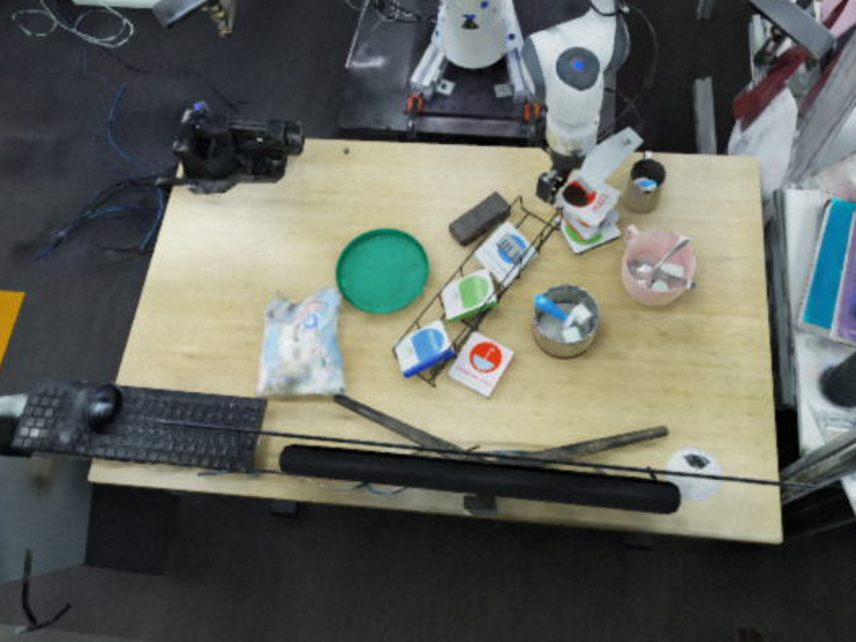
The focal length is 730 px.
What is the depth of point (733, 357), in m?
1.33
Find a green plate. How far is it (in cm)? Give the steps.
Pixel: (365, 266)
Endpoints: (335, 271), (429, 271)
Apparent span = 429 - 335 = 94 px
Actual span ~ 18.5 cm
Depth = focal length * actual span / apparent span = 730 * 18.5 / 94 = 143.7 cm
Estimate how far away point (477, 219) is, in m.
1.44
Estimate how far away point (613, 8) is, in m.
1.14
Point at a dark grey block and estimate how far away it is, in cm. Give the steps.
Pixel: (462, 229)
Endpoints: (453, 238), (506, 201)
Apparent span = sqrt((506 - 453)**2 + (238 - 201)**2) = 65 px
Actual span ~ 13.0 cm
Depth = focal length * actual span / apparent span = 730 * 13.0 / 65 = 146.0 cm
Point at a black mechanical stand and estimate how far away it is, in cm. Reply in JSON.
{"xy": [278, 141], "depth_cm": 145.5}
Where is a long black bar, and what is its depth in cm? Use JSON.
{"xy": [432, 474], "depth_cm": 88.8}
